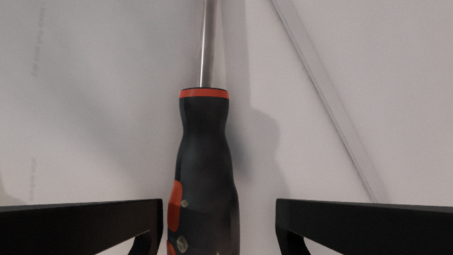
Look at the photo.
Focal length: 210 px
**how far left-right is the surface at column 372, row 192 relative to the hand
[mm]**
Looks like 70 mm right.

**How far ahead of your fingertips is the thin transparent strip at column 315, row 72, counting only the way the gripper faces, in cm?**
About 0.8 cm along the axis.

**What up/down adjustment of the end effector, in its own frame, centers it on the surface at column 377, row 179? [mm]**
Move 12 mm up.

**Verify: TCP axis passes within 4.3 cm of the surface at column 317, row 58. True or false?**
false

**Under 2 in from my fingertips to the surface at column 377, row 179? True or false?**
false

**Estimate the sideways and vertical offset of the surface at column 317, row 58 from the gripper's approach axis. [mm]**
It's 41 mm right and 65 mm up in the gripper's frame.

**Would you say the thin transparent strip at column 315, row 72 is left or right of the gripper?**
Right, as far as I can tell.

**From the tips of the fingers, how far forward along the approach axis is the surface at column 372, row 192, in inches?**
Around 0.4 in forward.

